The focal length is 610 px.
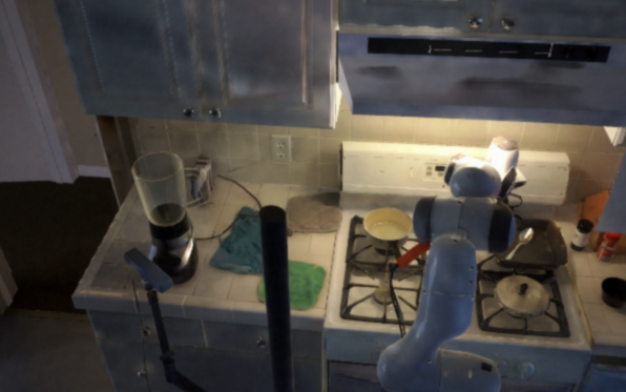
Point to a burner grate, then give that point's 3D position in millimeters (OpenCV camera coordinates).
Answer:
[358,220], at (159, 84, 2121)

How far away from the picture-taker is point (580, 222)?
1.953 metres

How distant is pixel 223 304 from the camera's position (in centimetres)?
184.0

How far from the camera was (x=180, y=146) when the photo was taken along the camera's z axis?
2235mm

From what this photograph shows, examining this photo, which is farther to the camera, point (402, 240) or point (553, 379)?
point (402, 240)

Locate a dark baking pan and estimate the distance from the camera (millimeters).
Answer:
(548,256), 1948 millimeters

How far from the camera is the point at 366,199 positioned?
2.162 meters

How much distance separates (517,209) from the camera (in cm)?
210.7

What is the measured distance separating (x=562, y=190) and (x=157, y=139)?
1.426 meters

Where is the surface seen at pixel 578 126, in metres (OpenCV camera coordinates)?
(0.873, -0.228, 1.995)

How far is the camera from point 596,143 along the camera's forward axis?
202.7 cm

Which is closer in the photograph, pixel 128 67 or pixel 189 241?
pixel 128 67

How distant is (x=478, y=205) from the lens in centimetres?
127.9

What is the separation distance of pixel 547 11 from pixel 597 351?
960 mm

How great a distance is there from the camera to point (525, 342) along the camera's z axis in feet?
5.620

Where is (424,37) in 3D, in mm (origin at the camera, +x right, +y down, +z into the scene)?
(283, -401, 1532)

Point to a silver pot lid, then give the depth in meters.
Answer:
[527,300], 1.778 meters

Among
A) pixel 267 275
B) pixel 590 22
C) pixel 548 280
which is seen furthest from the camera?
pixel 548 280

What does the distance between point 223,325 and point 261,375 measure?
0.267m

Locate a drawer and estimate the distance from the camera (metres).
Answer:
(125, 326), 1.943 metres

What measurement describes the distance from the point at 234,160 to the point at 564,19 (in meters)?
1.224
